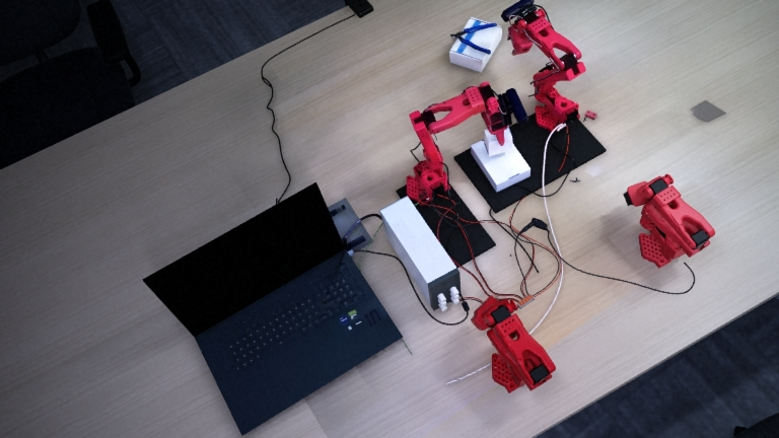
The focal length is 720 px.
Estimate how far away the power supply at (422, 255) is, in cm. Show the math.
Actual span ≈ 26.3 cm
Edges: (390, 204), (454, 304)
Span in the image = √((454 - 390)² + (304 - 204)²) = 119 px
Distance from the camera = focal length × actual span / span in the image = 720 × 26.3 / 119 = 159.1 cm
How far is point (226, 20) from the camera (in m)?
3.203
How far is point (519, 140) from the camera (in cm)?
179.4
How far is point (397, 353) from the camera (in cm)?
157.3
